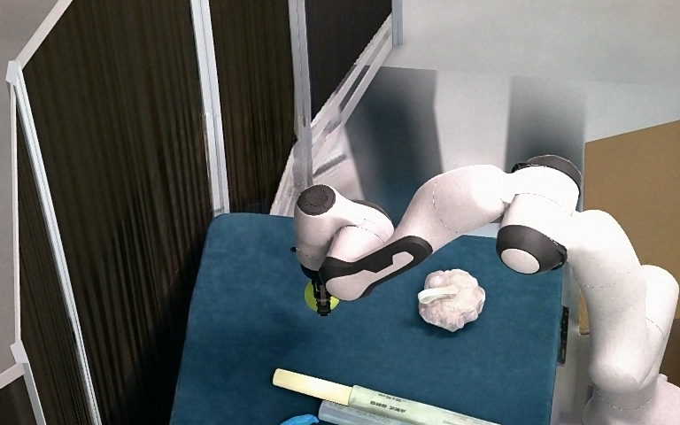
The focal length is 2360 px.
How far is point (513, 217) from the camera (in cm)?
394.5
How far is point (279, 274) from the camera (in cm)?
465.6
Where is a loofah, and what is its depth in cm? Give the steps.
Pixel: (448, 298)
Edges: (424, 288), (481, 310)
Size in the image = √((481 − 424)² + (310 − 288)²) = 61 px
Actual size ≈ 11.8 cm
Depth = focal length × actual size / size in the image = 2360 × 11.8 / 61 = 456.5 cm
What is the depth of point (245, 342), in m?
4.57
